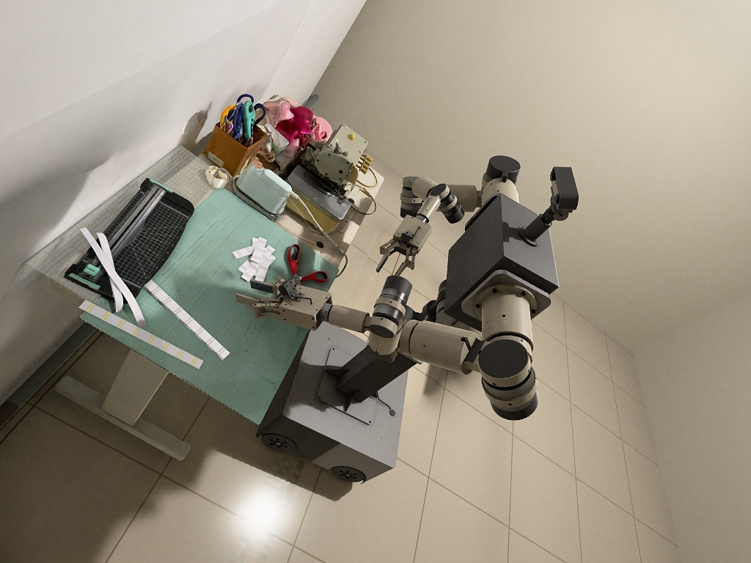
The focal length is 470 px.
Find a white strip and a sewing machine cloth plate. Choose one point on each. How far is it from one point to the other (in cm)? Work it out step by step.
White strip: pixel (133, 331), depth ~ 104.1 cm
Sewing machine cloth plate: pixel (312, 188), depth ~ 152.9 cm
Gap in the image plane ~ 52.6 cm
Depth gap = 152.9 - 104.1 = 48.8 cm
Distance = sqrt(gap in the image plane**2 + depth gap**2) = sqrt(52.6**2 + 48.8**2) = 71.8 cm
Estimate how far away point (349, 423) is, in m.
1.832
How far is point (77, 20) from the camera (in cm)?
66.9
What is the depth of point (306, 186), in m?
1.520
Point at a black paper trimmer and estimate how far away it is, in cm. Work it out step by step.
Position in the image: (155, 236)
Opposite edges: (117, 214), (169, 255)
Size in the image = sqrt((169 - 117)**2 + (255 - 214)**2) = 66 px
True size ~ 15.8 cm
Distance = focal length * true size / size in the image = 470 * 15.8 / 66 = 112.5 cm
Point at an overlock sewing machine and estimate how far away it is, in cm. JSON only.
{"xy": [323, 165], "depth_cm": 150.0}
